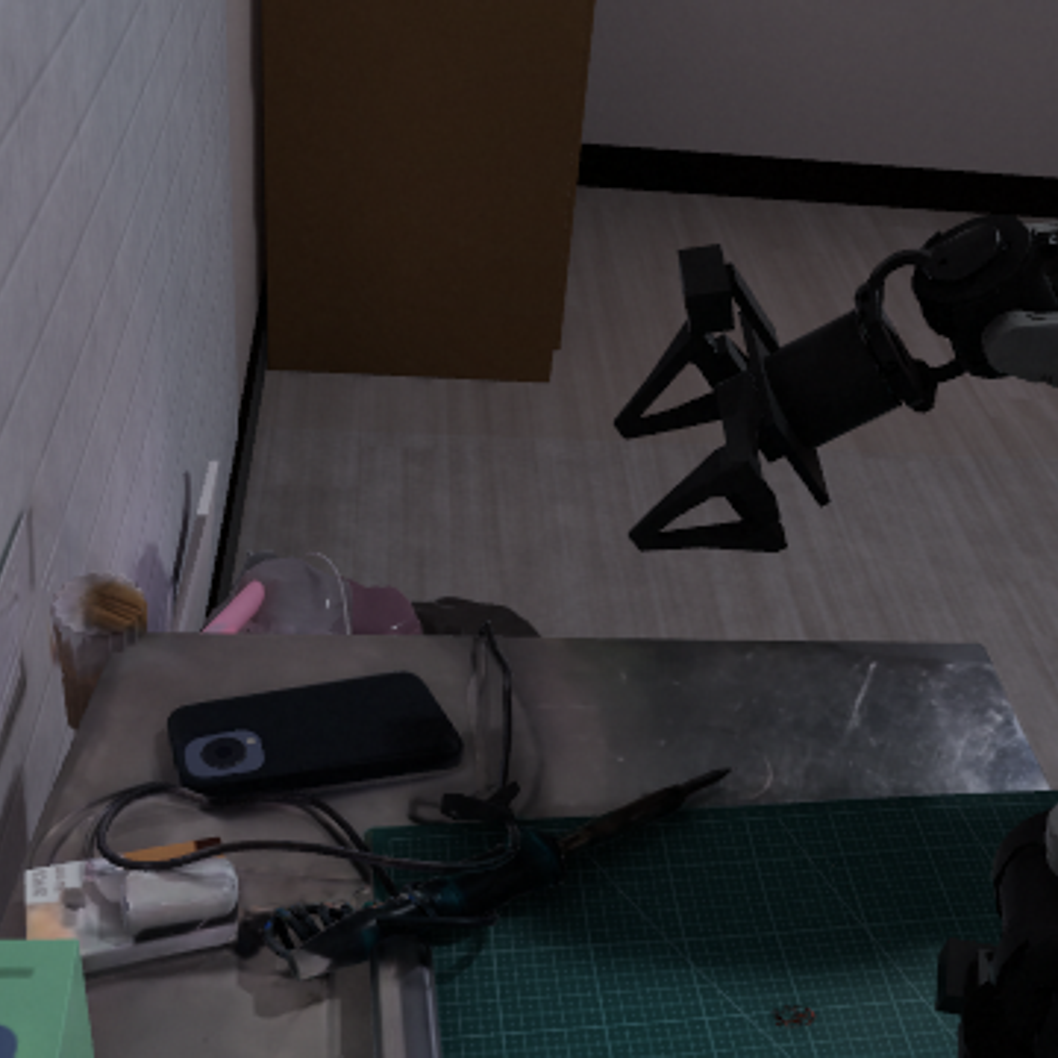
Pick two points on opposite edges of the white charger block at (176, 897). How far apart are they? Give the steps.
Real size: about 5.6 cm
Opposite edges: (121, 905), (237, 890)
Size in pixels = sqrt((237 - 121)^2 + (905 - 890)^2) = 117 px
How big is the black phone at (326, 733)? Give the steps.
Real size: about 16.0 cm
Opposite edges: (173, 755), (446, 716)
Size in pixels = sqrt((446 - 173)^2 + (755 - 716)^2) = 276 px
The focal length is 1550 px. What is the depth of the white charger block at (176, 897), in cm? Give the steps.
Distance = focal length * real size / size in pixels = 1550 * 5.6 / 117 = 74.2 cm
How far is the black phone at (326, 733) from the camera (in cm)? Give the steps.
Distance = focal length * real size / size in pixels = 1550 * 16.0 / 276 = 89.9 cm
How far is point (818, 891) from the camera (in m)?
0.878
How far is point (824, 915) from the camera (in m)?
0.865
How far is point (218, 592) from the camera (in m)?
2.150
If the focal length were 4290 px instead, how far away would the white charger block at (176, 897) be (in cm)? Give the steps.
Distance = focal length * real size / size in pixels = 4290 * 5.6 / 117 = 205.3 cm
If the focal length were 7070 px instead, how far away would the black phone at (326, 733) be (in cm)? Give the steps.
Distance = focal length * real size / size in pixels = 7070 * 16.0 / 276 = 409.9 cm
